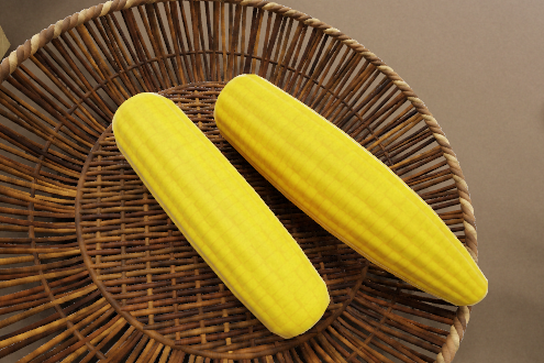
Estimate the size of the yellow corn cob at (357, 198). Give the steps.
Actual size ~ 17.2 cm
Opposite edges: (222, 90), (482, 299)
Apparent size = sqrt((482 - 222)**2 + (299 - 90)**2) = 334 px
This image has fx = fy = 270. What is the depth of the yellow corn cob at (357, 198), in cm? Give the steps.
Depth = focal length * actual size / apparent size = 270 * 17.2 / 334 = 13.9 cm
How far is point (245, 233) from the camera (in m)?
0.125
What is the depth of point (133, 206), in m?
0.171
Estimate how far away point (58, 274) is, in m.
0.138
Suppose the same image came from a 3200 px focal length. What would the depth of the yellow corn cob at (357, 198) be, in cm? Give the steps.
Depth = focal length * actual size / apparent size = 3200 * 17.2 / 334 = 164.8 cm
